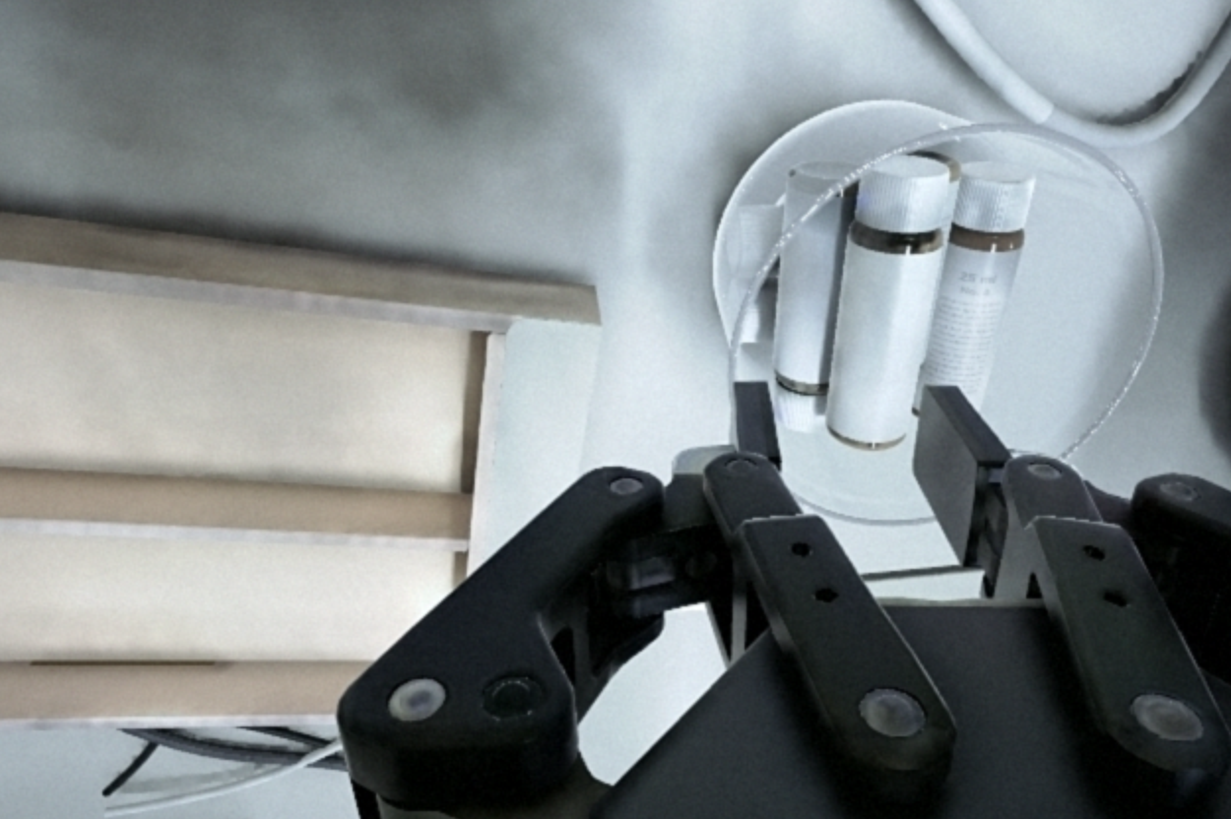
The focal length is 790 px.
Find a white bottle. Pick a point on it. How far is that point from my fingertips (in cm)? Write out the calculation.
Where the fingertips would meet: pixel (838, 423), depth ≈ 17.3 cm
White bottle: pixel (881, 422), depth ≈ 21.8 cm
Forward = object depth - fingertip depth = 21.8 - 17.3 = 4.5 cm
Right of the fingertips ≈ 2.0 cm
Down from the fingertips ≈ 0.1 cm
Straight-line distance = √(forward² + right² + down²) = √(4.5² + 2.0² + 0.1²) = 4.9 cm
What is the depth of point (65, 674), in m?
0.293
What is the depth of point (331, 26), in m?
0.208
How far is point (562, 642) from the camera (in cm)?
10.6
